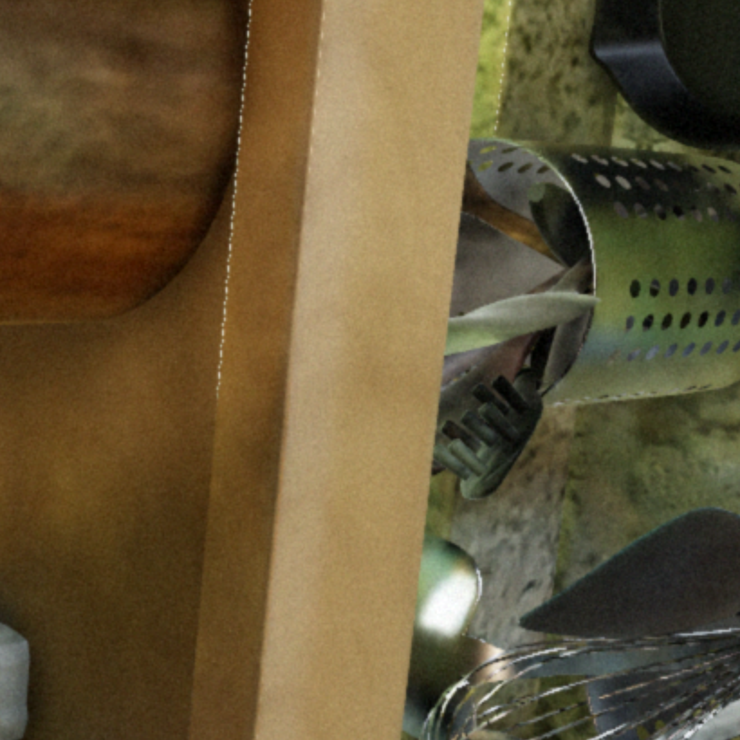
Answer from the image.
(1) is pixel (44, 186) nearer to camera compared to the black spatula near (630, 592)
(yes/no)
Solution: yes
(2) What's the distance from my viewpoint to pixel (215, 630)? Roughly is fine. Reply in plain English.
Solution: The depth is 28 centimetres.
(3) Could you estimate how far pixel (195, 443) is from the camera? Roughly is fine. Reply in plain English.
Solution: Looks like 28 centimetres.
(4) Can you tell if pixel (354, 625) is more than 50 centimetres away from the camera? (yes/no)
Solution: no
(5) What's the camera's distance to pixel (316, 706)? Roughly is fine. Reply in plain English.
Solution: The camera is 28 centimetres from pixel (316, 706).
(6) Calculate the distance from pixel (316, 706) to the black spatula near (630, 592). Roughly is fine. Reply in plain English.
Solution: Estimated: 25 centimetres.
